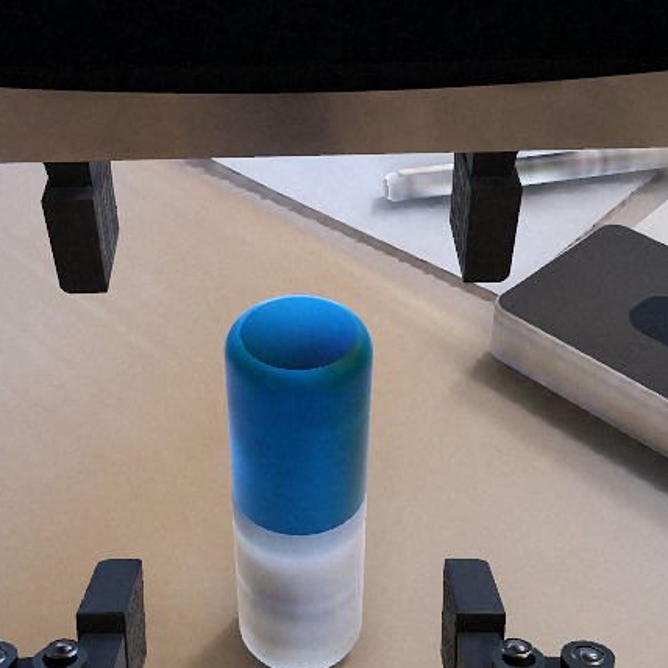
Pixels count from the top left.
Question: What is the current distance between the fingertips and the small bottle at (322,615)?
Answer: 3.8 cm

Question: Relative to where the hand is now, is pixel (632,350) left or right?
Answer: right

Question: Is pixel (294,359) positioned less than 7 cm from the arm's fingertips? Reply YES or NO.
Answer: YES

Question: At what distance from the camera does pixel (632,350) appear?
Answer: 29.4 cm

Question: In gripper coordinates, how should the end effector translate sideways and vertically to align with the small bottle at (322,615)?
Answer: 0.5 cm right and 2.0 cm down

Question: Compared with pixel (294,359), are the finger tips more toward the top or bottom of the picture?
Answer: bottom

